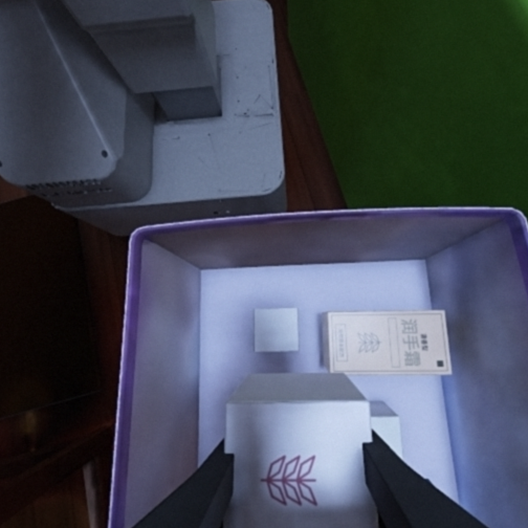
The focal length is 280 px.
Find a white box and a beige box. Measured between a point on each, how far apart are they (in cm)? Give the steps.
White box: pixel (310, 451), depth ≈ 7.4 cm
Beige box: pixel (399, 329), depth ≈ 23.0 cm
Difference in the image plane ≈ 8.8 cm
Depth difference = 23.0 - 7.4 = 15.6 cm
Distance = √(difference in the image plane² + depth difference²) = √(8.8² + 15.6²) = 17.9 cm
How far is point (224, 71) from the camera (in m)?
0.635
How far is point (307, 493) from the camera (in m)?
0.072
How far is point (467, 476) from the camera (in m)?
0.235
